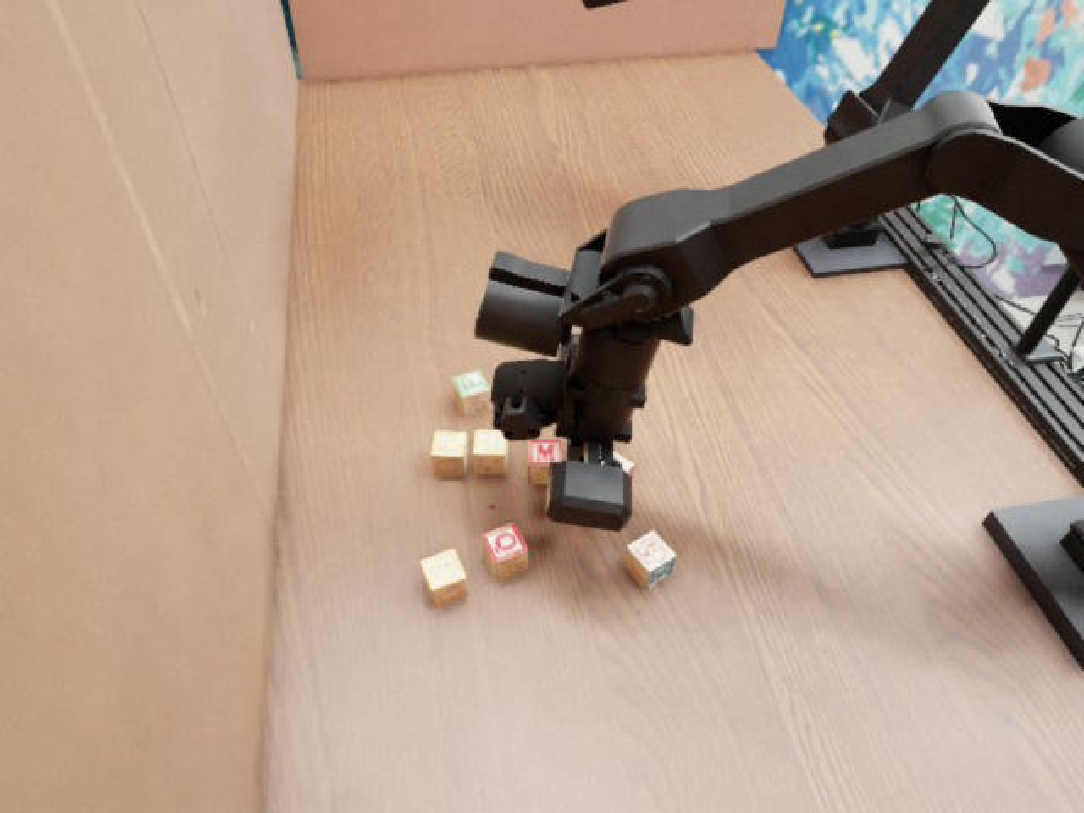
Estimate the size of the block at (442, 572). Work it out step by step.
True size ~ 3.9 cm
Opposite edges: (436, 555), (453, 600)
Apparent size = sqrt((453 - 436)**2 + (600 - 555)**2) = 48 px
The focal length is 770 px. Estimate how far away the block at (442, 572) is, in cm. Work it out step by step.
Distance from the camera = focal length * true size / apparent size = 770 * 3.9 / 48 = 62.6 cm
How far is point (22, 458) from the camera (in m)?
0.282
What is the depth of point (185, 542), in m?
0.443
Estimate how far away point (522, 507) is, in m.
0.703
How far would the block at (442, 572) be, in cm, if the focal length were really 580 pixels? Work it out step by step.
Distance from the camera = focal length * true size / apparent size = 580 * 3.9 / 48 = 47.1 cm
